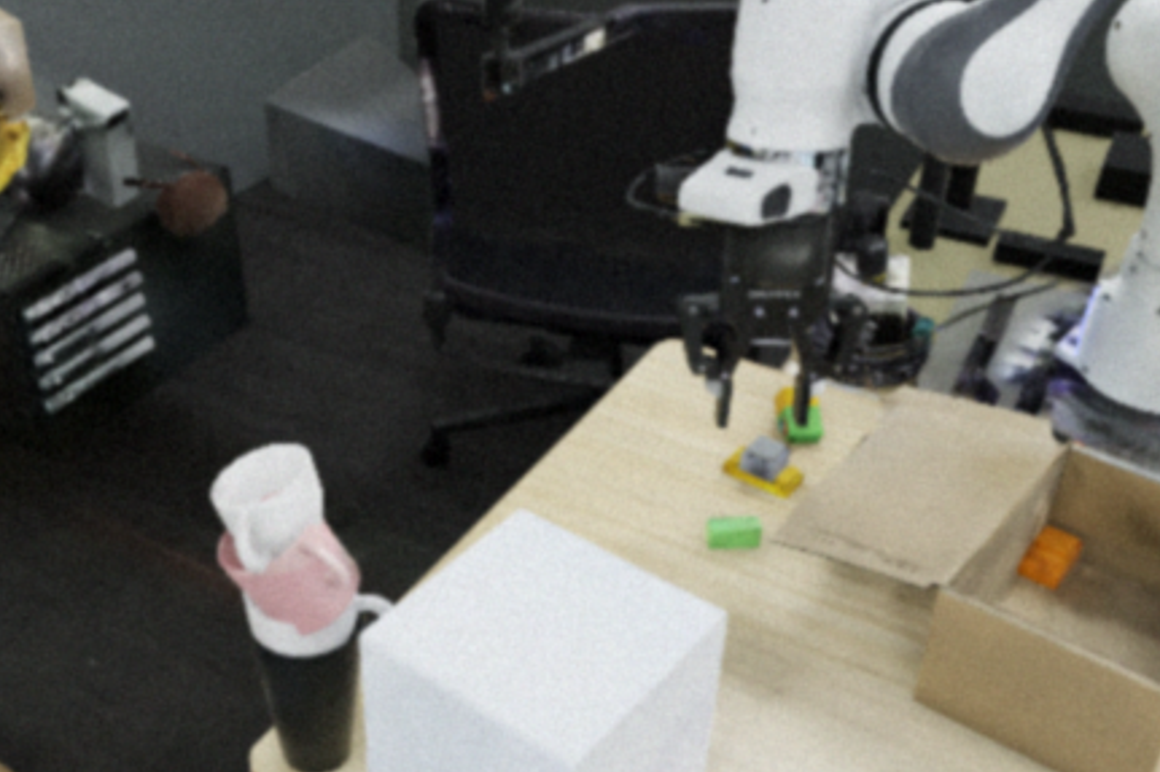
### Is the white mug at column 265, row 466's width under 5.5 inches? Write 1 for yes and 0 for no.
1

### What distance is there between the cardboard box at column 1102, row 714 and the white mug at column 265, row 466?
about 22.4 inches

